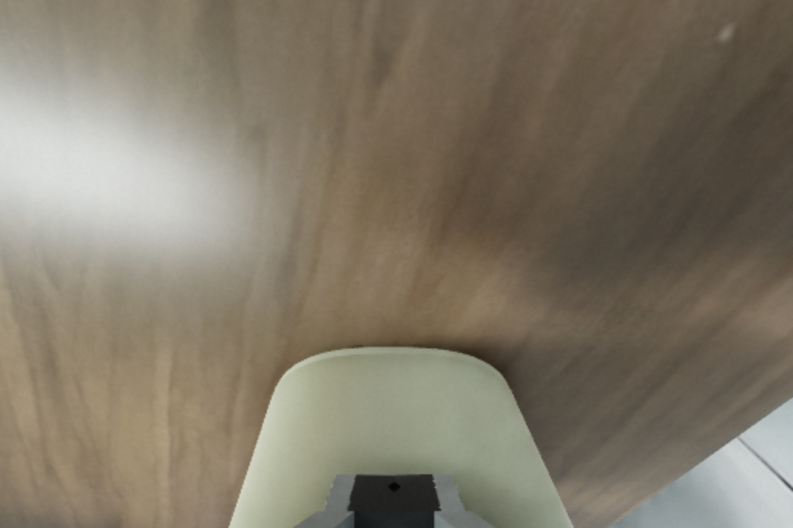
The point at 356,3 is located 14.0 cm from the end effector's fingertips.
